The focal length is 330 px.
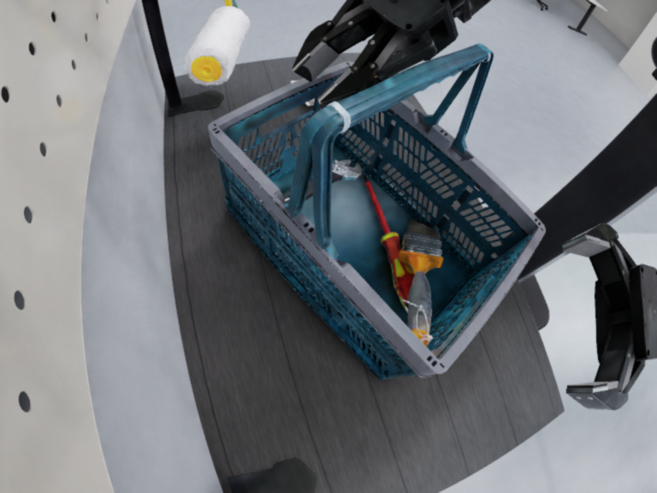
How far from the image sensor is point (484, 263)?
37.9 cm

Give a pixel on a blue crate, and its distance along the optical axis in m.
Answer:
(352, 300), 0.256 m

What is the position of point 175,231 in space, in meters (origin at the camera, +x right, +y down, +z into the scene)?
(-0.200, -0.020, 0.394)

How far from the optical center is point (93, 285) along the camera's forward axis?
0.543ft

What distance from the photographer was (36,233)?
0.077m

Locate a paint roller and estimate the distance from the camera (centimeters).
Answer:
[208,51], 20.2 centimeters

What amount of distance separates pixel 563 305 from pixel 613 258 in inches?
62.02

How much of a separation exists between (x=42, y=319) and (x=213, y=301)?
0.979 ft

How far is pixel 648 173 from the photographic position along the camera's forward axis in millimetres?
448

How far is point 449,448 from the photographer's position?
0.319 m

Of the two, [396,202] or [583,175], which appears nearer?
[396,202]

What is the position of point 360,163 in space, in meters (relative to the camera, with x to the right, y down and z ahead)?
(0.046, -0.120, 0.460)

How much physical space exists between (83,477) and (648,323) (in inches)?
13.63

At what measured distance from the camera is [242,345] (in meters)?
0.347

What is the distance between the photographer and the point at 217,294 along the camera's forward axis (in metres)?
0.368

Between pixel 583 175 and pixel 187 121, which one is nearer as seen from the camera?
pixel 187 121

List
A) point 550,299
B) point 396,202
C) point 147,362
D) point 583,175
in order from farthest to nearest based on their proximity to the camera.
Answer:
point 550,299 > point 583,175 > point 396,202 > point 147,362

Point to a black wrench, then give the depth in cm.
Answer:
(341, 173), 43.5 cm

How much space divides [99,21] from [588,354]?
2036mm

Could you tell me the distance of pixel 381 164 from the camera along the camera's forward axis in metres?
0.425
